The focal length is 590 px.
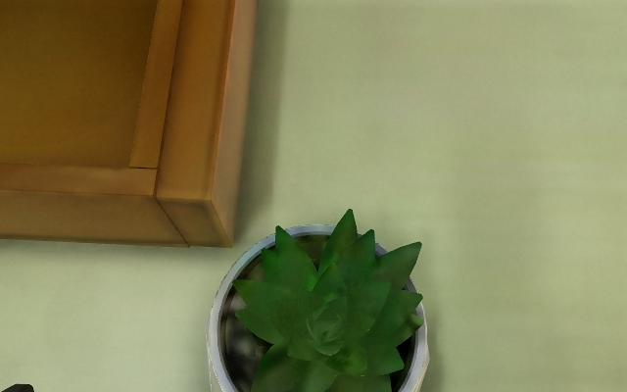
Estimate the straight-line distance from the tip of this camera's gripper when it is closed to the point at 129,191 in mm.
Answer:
78

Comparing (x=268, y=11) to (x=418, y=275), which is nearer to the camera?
(x=418, y=275)

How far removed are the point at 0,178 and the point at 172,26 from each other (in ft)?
0.21

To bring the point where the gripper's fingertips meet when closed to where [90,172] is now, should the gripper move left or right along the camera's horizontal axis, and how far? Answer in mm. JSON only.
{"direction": "left", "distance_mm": 59}

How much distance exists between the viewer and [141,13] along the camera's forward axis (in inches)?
9.02

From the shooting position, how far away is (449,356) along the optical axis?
0.19 metres

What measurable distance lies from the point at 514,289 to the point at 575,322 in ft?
0.07

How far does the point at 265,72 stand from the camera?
0.23 metres

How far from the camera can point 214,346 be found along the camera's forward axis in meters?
0.15

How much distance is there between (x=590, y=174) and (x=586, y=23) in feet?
0.22

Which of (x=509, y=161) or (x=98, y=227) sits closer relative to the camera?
(x=98, y=227)

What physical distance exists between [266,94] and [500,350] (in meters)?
0.12

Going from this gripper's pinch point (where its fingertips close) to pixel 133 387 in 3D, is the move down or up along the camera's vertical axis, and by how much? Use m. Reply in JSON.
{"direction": "down", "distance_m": 0.019}

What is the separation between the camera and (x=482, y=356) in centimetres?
18.9

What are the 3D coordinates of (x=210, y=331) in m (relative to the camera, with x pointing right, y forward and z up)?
(-0.026, 0.148, -0.034)

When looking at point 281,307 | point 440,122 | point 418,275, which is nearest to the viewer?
point 281,307

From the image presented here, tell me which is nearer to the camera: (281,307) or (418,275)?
(281,307)

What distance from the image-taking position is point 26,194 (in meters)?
0.16

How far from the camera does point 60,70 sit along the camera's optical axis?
220 mm

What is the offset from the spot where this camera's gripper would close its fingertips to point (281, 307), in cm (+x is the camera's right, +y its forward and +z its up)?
(-0.7, 2.9, 1.5)

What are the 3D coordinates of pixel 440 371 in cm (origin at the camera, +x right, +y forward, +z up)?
(4.0, 18.7, -5.6)

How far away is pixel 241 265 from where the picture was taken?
0.15 metres

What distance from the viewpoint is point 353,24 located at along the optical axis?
234 millimetres

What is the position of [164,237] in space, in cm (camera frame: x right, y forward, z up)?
(-4.8, 19.0, -1.3)

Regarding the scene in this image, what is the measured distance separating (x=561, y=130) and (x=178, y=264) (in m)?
0.15

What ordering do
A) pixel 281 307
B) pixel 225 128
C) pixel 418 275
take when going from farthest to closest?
pixel 418 275 → pixel 225 128 → pixel 281 307

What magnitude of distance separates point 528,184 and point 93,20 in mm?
175
